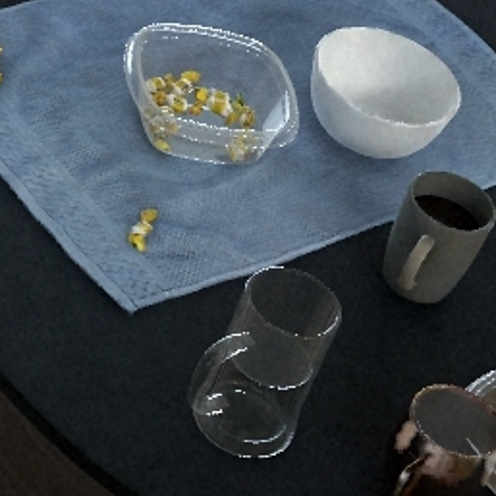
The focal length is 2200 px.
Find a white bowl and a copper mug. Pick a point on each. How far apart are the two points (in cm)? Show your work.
White bowl: at (402, 95), depth ≈ 234.1 cm
Copper mug: at (431, 479), depth ≈ 188.3 cm
Difference in the image plane ≈ 38.7 cm
Depth difference = 234.1 - 188.3 = 45.8 cm
Distance = √(difference in the image plane² + depth difference²) = √(38.7² + 45.8²) = 60.0 cm
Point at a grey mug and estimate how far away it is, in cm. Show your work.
Pixel: (429, 232)
Opposite edges: (405, 297), (465, 177)
Span in pixels = √((465 - 405)² + (297 - 177)²) = 134 px
Physical span ≈ 12.9 cm
Distance from the camera = focal length · physical span / span in pixels = 2200 · 12.9 / 134 = 211.8 cm
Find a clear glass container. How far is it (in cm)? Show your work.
Pixel: (253, 410)
Opposite edges: (224, 451), (299, 270)
Span in pixels = √((299 - 224)² + (451 - 270)²) = 196 px
Physical span ≈ 17.2 cm
Distance from the camera = focal length · physical span / span in pixels = 2200 · 17.2 / 196 = 193.1 cm
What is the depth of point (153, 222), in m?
2.11
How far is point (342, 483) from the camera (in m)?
1.95
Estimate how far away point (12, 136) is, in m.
2.14
